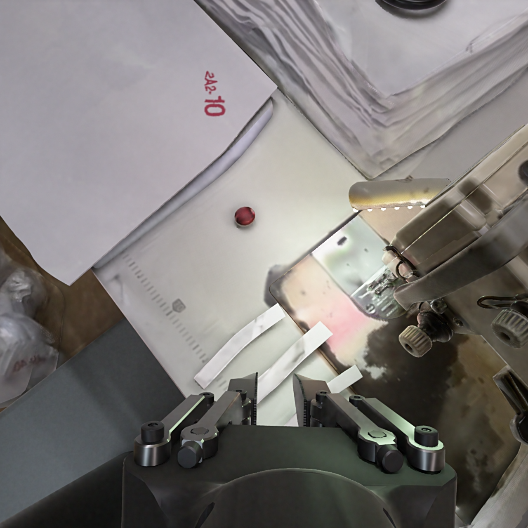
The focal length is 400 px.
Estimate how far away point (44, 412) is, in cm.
80.1
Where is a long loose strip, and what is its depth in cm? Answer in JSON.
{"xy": [268, 378], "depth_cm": 35.0}
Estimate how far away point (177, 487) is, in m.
0.10
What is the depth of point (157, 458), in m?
0.11
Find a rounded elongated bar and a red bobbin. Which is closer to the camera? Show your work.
Rounded elongated bar: pixel (408, 196), depth ≈ 29.3 cm
Red bobbin: pixel (248, 215), depth ≈ 38.6 cm
Comparison: 29.3 < 38.6
Closer: rounded elongated bar
